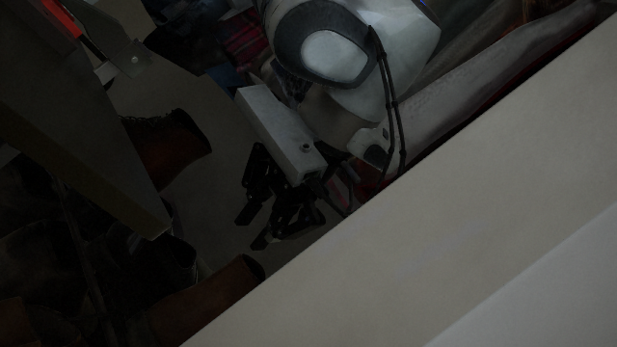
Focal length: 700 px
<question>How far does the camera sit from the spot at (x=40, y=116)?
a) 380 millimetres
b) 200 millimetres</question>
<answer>a) 380 millimetres</answer>
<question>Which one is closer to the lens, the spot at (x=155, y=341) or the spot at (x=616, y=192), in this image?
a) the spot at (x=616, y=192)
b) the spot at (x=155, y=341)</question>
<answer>a) the spot at (x=616, y=192)</answer>
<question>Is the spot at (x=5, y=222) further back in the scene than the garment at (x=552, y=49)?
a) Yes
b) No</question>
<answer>a) Yes</answer>
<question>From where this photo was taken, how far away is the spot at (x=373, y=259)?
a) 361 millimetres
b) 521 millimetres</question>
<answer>b) 521 millimetres</answer>
